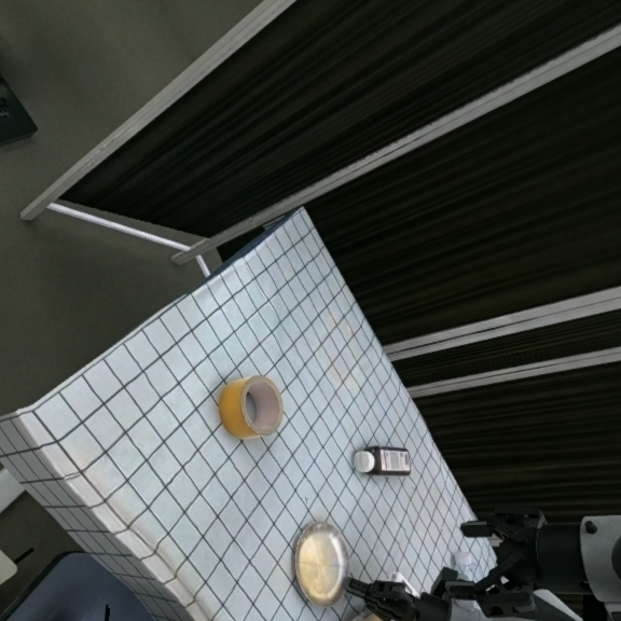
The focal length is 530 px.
Pixel (347, 378) is at a depth of 111.7 centimeters.
The real-world distance between the round metal plate at (326, 567) and the yellow tape roll at (264, 424) is approximately 28.6 centimeters.
Pixel (228, 223) has a depth from the camera of 159.6 centimeters.
In this image, the depth of the yellow tape roll at (264, 424) is roughly 85.3 centimeters.
The distance between the camera and the round metal plate at (326, 567) comes out to 89.8 centimeters.
From where the picture was taken, pixel (345, 445) is about 104.9 centimeters away.
The depth of pixel (464, 221) is 130.5 centimeters.
Straight-line distance, pixel (347, 378) to pixel (209, 53): 66.1 centimeters.
